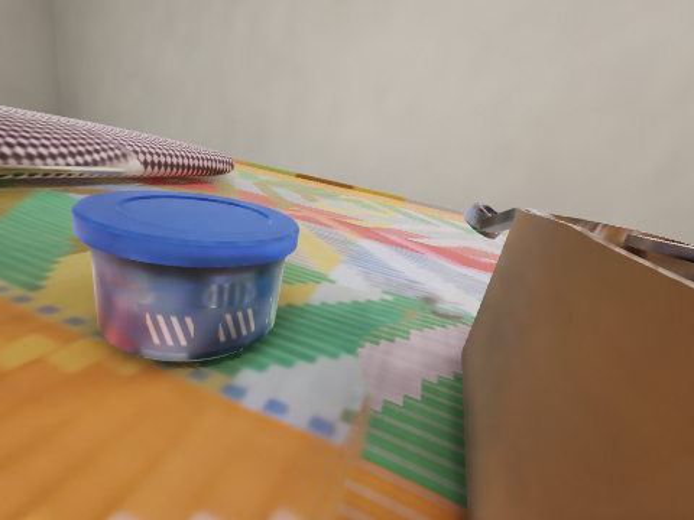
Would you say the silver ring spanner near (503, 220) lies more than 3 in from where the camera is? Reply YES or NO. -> YES
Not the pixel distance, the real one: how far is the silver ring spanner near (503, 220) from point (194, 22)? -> approx. 72.6 in
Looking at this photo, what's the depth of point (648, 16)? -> approx. 42.1 in
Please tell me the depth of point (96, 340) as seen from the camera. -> approx. 5.0 in
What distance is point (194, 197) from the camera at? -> approx. 6.8 in
